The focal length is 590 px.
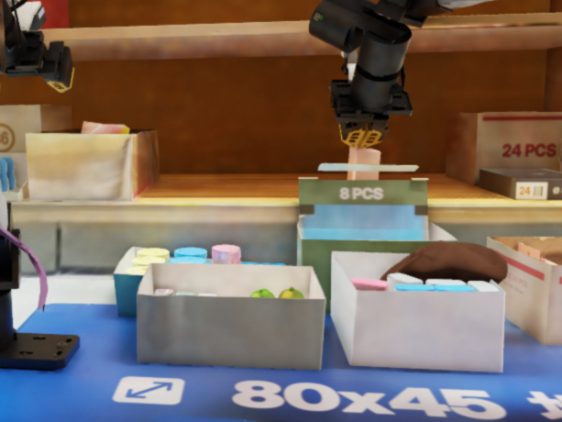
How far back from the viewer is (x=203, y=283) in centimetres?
73.5

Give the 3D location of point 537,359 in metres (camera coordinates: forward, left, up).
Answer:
(0.694, -0.257, -0.152)

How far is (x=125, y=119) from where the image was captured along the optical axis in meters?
1.256

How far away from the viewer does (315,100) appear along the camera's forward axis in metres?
1.285

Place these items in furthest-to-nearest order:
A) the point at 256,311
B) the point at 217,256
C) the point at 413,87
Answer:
the point at 413,87, the point at 217,256, the point at 256,311

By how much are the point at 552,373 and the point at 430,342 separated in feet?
0.393

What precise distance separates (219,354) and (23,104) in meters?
0.882

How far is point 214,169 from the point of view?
1291 mm

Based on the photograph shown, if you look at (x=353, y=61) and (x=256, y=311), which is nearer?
(x=256, y=311)

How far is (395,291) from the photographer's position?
2.057 ft

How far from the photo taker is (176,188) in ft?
3.415

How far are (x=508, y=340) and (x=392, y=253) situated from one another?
153 millimetres

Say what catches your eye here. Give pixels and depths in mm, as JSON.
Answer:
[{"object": "white open-top box", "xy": [436, 316], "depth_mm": 636}, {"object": "black display box", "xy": [528, 184], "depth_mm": 956}, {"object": "cardboard box", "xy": [129, 176], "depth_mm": 881}]

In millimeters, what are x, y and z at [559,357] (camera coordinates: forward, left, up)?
(703, -281, -151)

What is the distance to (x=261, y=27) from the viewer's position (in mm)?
884

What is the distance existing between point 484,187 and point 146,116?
667 millimetres

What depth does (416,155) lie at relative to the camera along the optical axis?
1323mm

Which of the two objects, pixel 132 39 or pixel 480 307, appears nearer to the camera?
pixel 480 307
